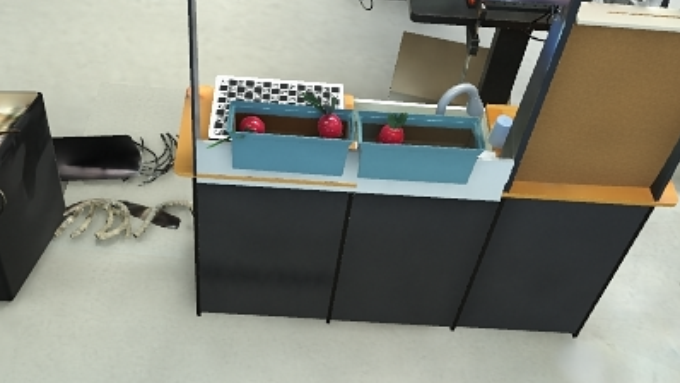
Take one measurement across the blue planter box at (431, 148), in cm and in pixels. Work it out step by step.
Physical span ≈ 25.5 cm
Endpoints: (357, 144), (483, 151)
Span in the image = √((483 - 357)² + (151 - 144)²) = 126 px
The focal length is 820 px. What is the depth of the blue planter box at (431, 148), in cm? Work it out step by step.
Depth = focal length · physical span / span in the image = 820 · 25.5 / 126 = 166.0 cm
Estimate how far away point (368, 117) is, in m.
1.72
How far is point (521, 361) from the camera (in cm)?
218.0
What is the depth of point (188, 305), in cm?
222.5
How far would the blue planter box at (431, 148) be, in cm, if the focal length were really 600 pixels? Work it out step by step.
Depth = focal length · physical span / span in the image = 600 · 25.5 / 126 = 121.4 cm
